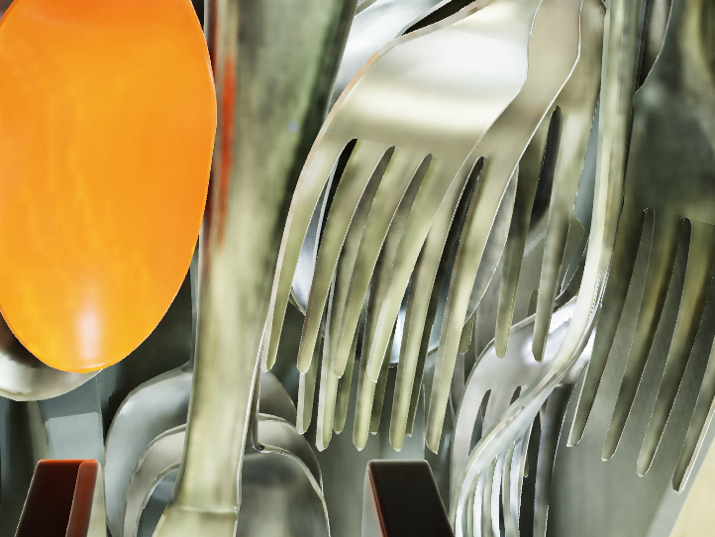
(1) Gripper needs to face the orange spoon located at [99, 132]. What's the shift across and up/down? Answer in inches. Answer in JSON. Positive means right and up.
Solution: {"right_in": -0.7, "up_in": 1.3}
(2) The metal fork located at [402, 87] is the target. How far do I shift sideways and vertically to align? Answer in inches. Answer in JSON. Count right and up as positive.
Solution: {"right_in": 0.9, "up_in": 1.6}
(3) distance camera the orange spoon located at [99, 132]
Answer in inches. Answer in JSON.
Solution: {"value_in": 5.6}
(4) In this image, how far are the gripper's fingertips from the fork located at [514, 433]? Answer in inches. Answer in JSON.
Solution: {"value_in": 4.6}
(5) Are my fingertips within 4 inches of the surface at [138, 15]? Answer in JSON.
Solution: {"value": true}
